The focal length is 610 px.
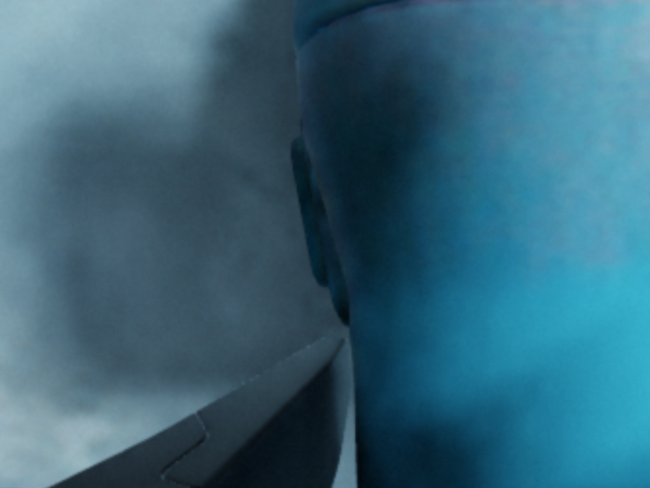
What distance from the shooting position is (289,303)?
15.3 cm

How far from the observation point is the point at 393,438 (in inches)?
2.97

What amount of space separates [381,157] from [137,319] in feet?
0.35

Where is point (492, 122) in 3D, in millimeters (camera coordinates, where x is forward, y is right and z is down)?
(63, 18, -13)

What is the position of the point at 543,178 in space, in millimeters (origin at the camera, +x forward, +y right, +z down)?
(63, 24, -7)

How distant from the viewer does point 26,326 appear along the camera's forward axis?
0.17m

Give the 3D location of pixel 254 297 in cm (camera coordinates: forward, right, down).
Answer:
(15.5, -1.6, 1.3)

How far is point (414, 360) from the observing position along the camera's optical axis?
0.237 ft

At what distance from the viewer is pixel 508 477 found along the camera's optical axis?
0.219ft

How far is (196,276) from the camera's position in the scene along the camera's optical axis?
6.21 inches

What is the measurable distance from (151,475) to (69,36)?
135 millimetres

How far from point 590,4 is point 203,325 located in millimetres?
120

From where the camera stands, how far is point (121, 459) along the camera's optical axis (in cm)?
6.7

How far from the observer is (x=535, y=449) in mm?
66

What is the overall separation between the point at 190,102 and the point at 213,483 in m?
0.12

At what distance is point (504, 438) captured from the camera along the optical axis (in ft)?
0.22
